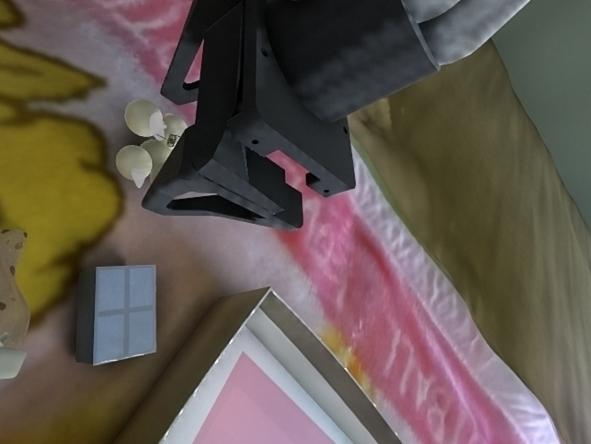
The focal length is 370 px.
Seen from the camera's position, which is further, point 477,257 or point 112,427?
point 477,257

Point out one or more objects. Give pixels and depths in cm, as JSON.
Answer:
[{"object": "small blue box", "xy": [116, 313], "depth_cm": 16.3}]

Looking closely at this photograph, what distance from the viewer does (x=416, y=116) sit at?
1.933ft

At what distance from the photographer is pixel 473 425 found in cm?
40.4

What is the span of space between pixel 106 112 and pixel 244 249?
0.403 feet

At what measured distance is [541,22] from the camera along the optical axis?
1.252 m

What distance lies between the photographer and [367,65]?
0.411 feet

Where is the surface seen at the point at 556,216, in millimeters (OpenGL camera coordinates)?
(747, 24, -1122)

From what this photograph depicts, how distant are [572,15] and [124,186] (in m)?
1.544

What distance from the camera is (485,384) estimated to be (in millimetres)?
452

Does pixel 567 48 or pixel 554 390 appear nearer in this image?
pixel 554 390

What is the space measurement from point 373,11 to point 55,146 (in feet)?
0.536

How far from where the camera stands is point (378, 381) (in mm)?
330

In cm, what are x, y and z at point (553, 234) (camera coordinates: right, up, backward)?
(66.9, -2.7, -102.3)

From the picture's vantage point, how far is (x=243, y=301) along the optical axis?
0.215m

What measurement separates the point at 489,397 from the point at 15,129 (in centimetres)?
50.6

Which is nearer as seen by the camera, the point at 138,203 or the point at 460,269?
the point at 138,203

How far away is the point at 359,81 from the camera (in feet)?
0.429
